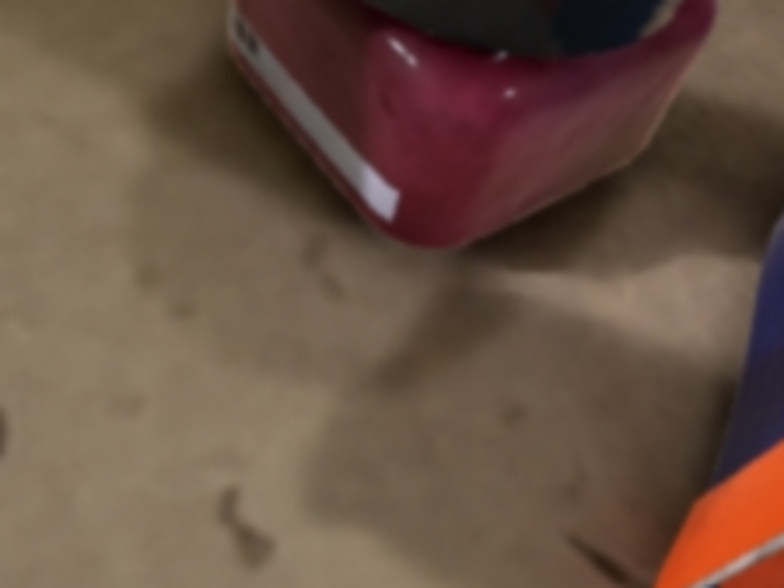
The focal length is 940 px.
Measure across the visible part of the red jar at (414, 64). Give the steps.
True size: about 9.9 cm
Opposite edges: (231, 11), (650, 133)
Apparent size = sqrt((650 - 231)^2 + (133 - 11)^2) = 436 px
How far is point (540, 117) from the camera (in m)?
0.18
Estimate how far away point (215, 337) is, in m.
0.19
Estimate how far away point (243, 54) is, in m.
0.22
